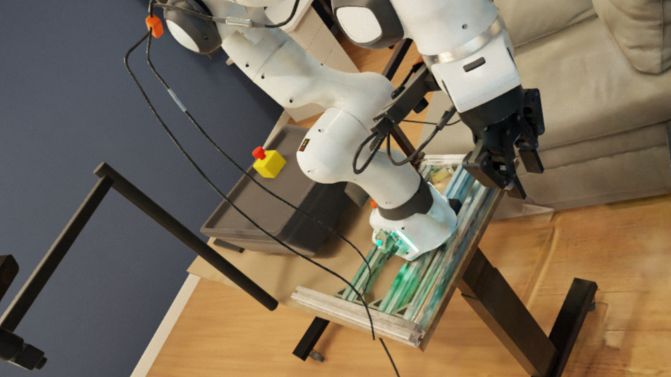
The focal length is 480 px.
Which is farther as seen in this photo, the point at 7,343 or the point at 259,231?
the point at 259,231

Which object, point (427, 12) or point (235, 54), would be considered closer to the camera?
point (427, 12)

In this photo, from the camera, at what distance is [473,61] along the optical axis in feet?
1.513

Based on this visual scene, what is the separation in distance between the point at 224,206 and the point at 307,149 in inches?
29.11

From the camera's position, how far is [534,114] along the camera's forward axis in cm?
58.6

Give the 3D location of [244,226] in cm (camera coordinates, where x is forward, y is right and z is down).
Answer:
(142.0, -26.5, 11.1)

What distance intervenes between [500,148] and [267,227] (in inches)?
34.69

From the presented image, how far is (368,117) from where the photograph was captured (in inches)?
36.03

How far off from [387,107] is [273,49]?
38.9 cm

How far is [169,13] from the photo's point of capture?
77.6 centimetres

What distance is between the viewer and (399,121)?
552 millimetres

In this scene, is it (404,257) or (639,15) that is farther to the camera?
(639,15)

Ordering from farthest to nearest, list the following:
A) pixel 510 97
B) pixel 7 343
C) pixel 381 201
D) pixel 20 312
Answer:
pixel 381 201, pixel 20 312, pixel 7 343, pixel 510 97

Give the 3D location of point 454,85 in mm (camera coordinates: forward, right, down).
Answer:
(461, 114, -98)

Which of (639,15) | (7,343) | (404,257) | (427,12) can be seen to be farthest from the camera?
(639,15)

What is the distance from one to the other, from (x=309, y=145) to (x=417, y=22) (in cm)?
45.4

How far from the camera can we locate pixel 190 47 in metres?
0.812

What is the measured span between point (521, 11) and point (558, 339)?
125.4 cm

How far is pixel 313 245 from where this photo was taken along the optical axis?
1341 millimetres

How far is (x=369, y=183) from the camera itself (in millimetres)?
971

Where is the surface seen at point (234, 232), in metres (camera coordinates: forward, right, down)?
(1.369, -0.283, 0.124)

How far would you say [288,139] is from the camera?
1.652 m

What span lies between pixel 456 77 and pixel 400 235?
632mm
